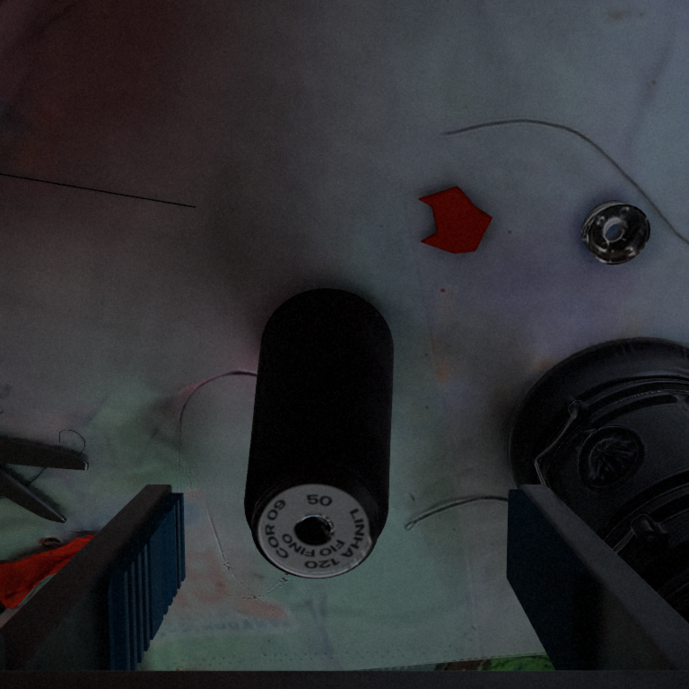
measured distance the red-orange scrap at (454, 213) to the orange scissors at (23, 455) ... 20.3 centimetres
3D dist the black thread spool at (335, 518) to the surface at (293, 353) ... 6.4 centimetres
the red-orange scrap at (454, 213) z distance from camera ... 25.5 centimetres
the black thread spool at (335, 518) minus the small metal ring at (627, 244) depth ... -7.9 centimetres
